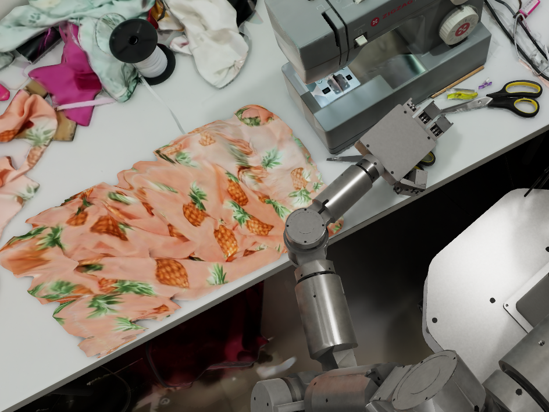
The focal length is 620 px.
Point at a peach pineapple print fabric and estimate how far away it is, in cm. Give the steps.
Location: (161, 215)
Opposite edges: (40, 302), (309, 152)
Apparent size = √((309 - 40)² + (302 - 152)²) = 308 px
True size ≈ 55.8 cm
Distance from the camera = focal length × true size / apparent size = 620 × 55.8 / 308 = 112.3 cm
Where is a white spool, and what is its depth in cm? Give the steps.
Location: (130, 43)
Opposite edges: (118, 24), (168, 78)
Apparent size = √((168 - 118)² + (78 - 24)²) = 74 px
True size ≈ 14.0 cm
Distance from the camera = focal length × true size / apparent size = 620 × 14.0 / 74 = 117.3 cm
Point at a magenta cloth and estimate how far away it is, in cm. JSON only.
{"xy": [59, 82], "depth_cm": 126.5}
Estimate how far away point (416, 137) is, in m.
1.042
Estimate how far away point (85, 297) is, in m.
1.118
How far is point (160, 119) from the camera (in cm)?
125.1
